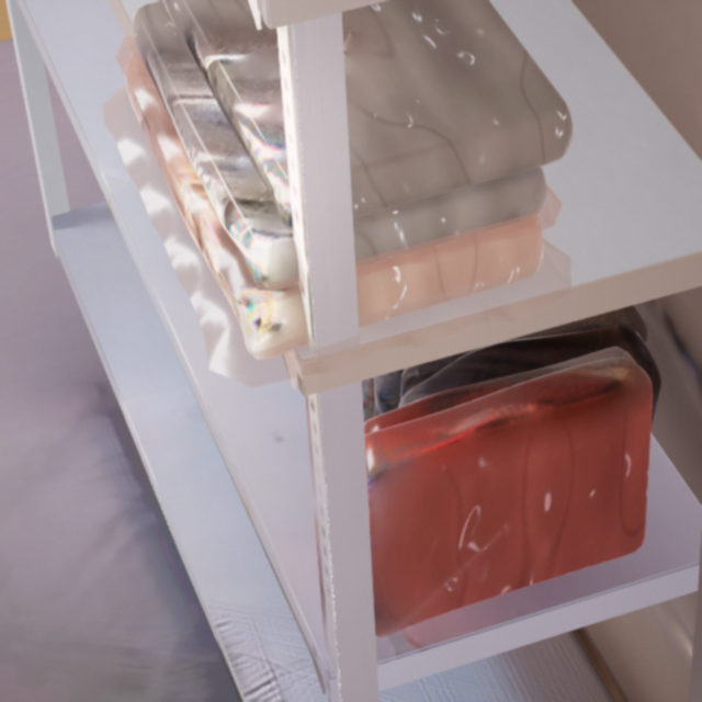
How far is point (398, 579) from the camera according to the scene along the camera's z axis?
2.048 meters

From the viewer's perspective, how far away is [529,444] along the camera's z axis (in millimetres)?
2015

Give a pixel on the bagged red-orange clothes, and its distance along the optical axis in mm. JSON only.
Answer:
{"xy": [532, 487], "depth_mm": 2055}

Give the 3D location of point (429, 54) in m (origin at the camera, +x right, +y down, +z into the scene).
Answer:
(0.067, -0.254, 1.891)

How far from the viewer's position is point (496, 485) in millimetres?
2034

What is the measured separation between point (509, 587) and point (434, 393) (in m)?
0.202

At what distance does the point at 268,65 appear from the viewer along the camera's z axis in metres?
1.890

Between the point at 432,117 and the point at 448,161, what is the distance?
44mm

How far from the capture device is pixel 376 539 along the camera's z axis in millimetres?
2008

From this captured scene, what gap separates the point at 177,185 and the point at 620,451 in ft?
1.603

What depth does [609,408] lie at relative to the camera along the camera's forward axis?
2022 mm

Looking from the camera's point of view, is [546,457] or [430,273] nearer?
[430,273]

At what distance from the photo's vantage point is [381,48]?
1899 millimetres

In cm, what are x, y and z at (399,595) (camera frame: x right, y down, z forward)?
(4.6, 22.8, 206.3)

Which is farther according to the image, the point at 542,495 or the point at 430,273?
the point at 542,495

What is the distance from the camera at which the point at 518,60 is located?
187.8 cm

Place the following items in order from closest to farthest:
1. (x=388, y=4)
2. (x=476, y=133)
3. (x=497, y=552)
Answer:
(x=476, y=133) < (x=388, y=4) < (x=497, y=552)

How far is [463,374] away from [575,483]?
0.521ft
